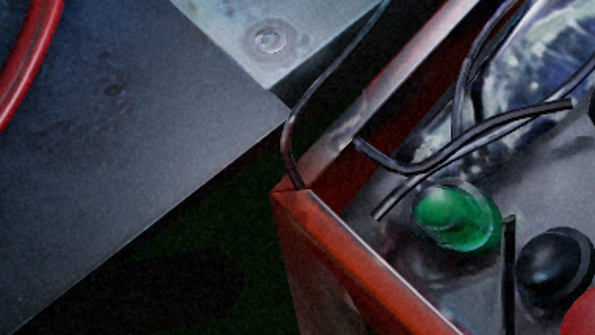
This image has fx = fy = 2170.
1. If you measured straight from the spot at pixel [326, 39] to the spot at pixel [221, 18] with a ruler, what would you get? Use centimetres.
approx. 4.3 centimeters
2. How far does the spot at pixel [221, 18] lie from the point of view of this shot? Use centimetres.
approx. 84.0 centimeters
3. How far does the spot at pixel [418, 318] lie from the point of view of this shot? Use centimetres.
approx. 80.3 centimeters
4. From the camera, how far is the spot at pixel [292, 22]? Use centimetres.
approx. 83.6 centimeters
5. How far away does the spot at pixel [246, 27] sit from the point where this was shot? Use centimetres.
approx. 83.6 centimeters
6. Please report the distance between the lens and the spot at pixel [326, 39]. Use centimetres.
approx. 83.1 centimeters
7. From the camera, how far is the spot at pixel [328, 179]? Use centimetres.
approx. 83.9 centimeters
